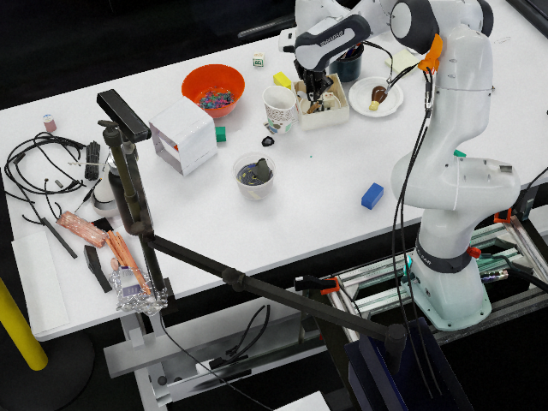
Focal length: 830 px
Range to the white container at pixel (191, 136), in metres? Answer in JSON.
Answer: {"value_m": 2.11}
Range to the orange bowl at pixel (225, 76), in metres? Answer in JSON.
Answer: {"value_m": 2.36}
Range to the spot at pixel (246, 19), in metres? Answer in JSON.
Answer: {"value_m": 3.71}
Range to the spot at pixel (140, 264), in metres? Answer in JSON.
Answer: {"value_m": 2.04}
